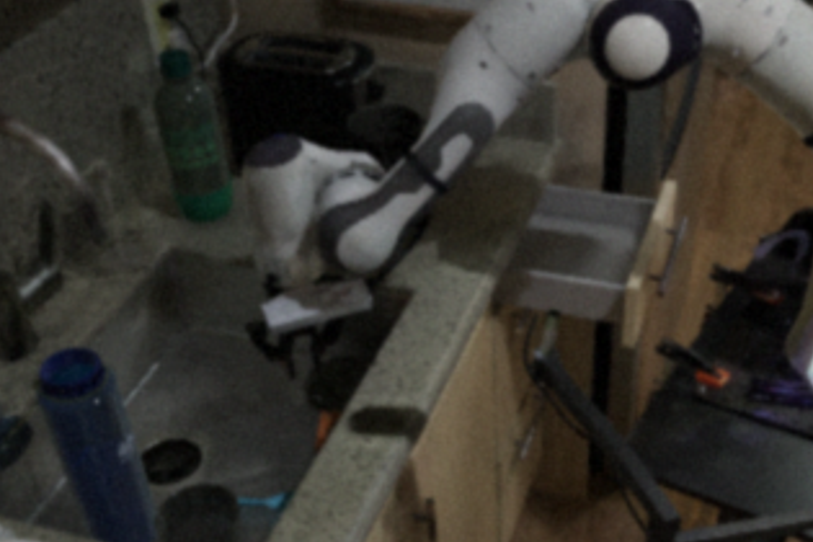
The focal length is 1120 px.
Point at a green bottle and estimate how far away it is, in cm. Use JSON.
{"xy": [197, 122], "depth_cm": 157.9}
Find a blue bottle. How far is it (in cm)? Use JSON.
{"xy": [89, 468], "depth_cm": 129.0}
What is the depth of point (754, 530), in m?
1.043
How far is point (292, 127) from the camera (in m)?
1.678
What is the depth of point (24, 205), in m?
1.516
